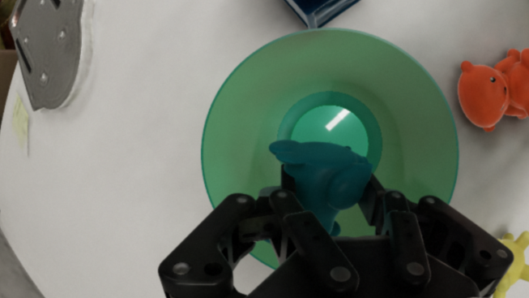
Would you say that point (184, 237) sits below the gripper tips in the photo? Yes.
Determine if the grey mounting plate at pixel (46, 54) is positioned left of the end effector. Yes.
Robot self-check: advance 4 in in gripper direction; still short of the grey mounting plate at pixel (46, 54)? Yes.
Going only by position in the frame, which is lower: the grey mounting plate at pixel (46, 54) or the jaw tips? The jaw tips.
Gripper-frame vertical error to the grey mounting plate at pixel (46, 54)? Up by 4.3 in.
